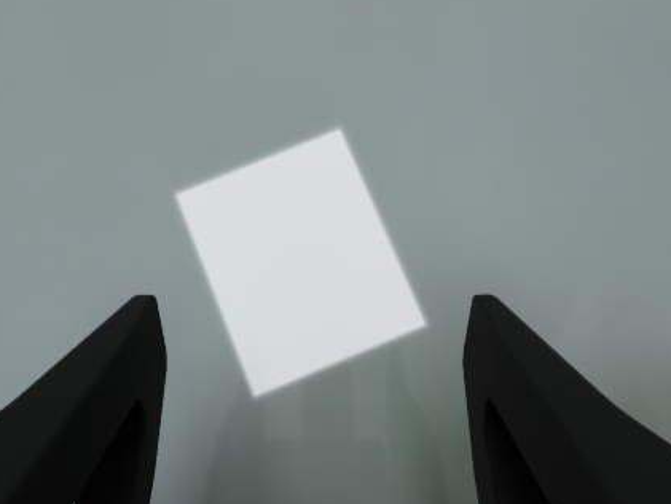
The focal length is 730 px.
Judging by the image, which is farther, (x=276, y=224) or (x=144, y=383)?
(x=276, y=224)

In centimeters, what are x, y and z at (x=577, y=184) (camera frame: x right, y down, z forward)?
(6.1, -1.7, 18.5)

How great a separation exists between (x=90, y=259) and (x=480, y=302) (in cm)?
11.4

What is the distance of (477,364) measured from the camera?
102 mm

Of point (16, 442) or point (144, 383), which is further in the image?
point (144, 383)

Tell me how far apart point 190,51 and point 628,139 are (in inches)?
4.54

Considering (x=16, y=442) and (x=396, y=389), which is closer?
(x=16, y=442)

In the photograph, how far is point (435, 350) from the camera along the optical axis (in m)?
0.18

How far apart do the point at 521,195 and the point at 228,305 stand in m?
0.08

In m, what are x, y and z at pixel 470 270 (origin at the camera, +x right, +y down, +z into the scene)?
(0.033, 0.005, 0.181)

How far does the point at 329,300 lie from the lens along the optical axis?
0.18 metres

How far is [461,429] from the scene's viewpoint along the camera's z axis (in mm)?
174

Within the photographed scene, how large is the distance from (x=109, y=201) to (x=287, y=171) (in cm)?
4.6

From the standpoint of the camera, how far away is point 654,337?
0.18 metres

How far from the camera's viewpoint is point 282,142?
7.32 inches

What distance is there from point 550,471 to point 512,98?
5.24 inches

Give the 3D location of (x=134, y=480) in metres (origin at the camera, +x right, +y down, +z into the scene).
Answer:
(-0.026, 0.030, 0.094)

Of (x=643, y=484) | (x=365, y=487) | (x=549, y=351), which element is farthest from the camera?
(x=365, y=487)

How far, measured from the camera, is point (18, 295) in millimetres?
179

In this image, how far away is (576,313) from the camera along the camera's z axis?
0.588 feet

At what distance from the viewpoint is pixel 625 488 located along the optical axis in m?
0.06

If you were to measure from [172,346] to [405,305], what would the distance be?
5.8 centimetres

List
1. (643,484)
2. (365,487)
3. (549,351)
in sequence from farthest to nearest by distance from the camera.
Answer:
(365,487) → (549,351) → (643,484)
